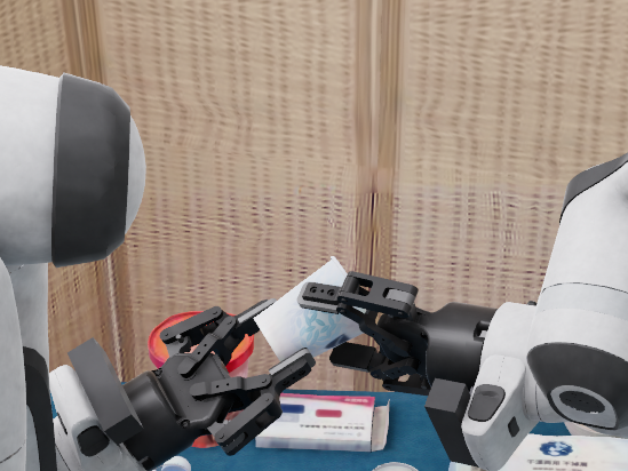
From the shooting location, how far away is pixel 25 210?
67.2cm

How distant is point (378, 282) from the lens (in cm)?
102.4

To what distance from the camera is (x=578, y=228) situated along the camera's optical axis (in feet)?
3.000

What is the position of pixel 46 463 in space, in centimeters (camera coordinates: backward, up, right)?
(-90.4, -15.8, -18.5)

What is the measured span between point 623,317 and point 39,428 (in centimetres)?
39.9

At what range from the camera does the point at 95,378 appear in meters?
1.056

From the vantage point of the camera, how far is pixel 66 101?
26.85 inches

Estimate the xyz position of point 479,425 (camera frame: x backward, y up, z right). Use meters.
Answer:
(-0.965, -0.141, 0.123)

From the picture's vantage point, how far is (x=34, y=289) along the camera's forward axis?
85.6 centimetres

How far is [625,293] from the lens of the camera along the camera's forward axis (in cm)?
87.8

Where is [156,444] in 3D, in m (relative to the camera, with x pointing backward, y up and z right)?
(-1.079, -0.172, -0.130)

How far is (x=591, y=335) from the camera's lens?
2.849ft

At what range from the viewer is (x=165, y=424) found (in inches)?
42.37
